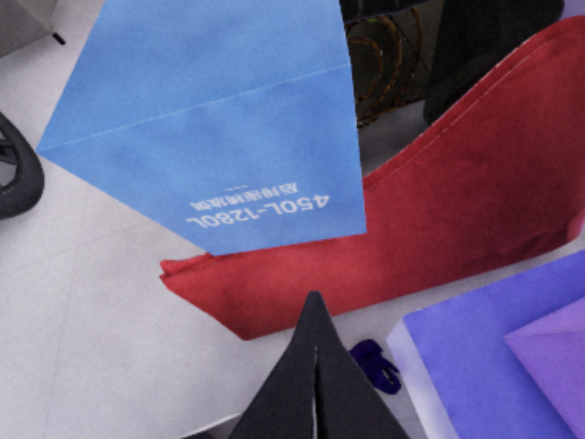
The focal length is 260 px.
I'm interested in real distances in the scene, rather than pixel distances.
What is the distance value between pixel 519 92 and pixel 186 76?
549 millimetres

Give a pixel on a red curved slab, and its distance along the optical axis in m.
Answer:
[519, 165], 0.493 m

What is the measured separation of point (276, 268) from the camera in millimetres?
537

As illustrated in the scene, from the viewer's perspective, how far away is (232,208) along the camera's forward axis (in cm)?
36.2

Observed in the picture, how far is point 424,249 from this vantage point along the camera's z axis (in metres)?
0.559

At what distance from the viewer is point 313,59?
8.23 inches

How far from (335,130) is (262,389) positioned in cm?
22.9

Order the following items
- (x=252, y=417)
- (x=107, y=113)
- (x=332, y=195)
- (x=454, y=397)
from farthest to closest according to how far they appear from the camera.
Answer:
(x=332, y=195)
(x=107, y=113)
(x=454, y=397)
(x=252, y=417)

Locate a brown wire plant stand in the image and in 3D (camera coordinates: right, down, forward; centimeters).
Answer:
(397, 40), at (29.3, -47.7, 73.8)

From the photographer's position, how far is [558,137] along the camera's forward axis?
476 millimetres

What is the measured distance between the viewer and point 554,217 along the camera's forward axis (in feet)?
1.746

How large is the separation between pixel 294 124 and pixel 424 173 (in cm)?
36.2

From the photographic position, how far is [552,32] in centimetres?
45.3

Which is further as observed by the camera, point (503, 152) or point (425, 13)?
point (425, 13)

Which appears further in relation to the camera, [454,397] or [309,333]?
[454,397]

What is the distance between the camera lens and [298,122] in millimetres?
239

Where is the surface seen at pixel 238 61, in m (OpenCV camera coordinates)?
(-0.043, -0.130, 0.238)

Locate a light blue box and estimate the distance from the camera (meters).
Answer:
[240, 53], 0.243 meters

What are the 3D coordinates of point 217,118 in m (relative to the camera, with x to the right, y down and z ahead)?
(-0.061, -0.083, 0.235)

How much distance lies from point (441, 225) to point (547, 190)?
224mm
